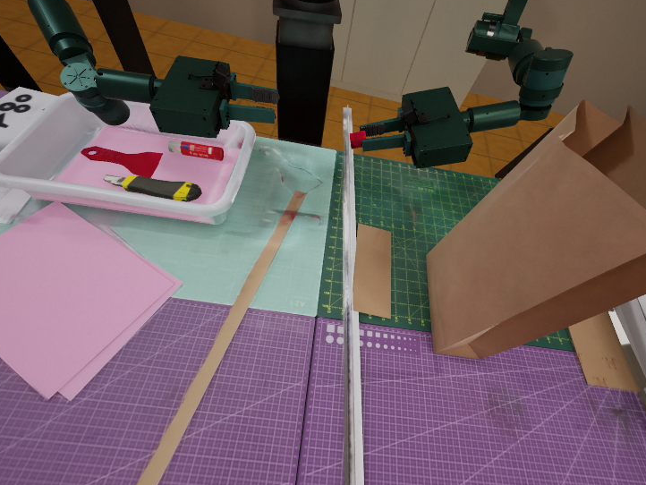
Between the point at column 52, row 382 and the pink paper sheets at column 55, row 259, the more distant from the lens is the pink paper sheets at column 55, row 259.
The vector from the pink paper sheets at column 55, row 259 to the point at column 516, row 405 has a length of 83 centimeters.
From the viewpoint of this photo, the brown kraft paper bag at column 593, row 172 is 22 centimeters away.
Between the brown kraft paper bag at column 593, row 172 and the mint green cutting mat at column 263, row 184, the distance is 56 centimeters.
